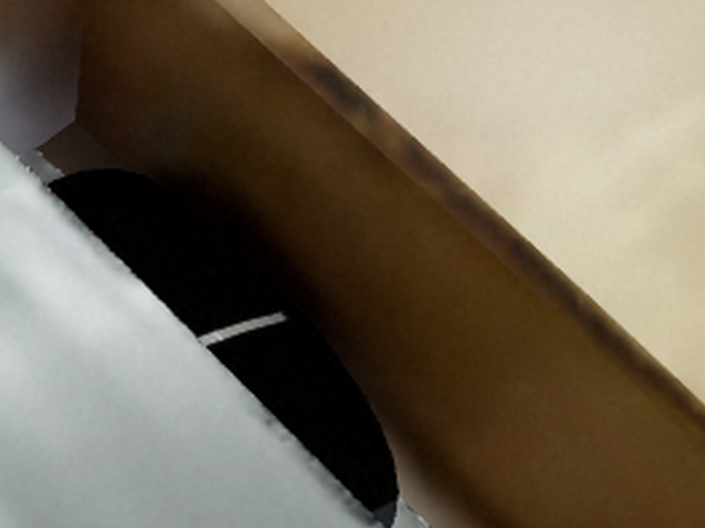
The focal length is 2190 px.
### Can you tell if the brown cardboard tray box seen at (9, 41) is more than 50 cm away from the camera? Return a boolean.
false

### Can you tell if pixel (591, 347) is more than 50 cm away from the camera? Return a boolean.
false

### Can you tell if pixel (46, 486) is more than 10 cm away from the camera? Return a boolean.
true

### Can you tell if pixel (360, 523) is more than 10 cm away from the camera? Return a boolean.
true

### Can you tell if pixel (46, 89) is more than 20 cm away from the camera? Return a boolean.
true

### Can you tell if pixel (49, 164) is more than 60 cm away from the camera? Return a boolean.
false

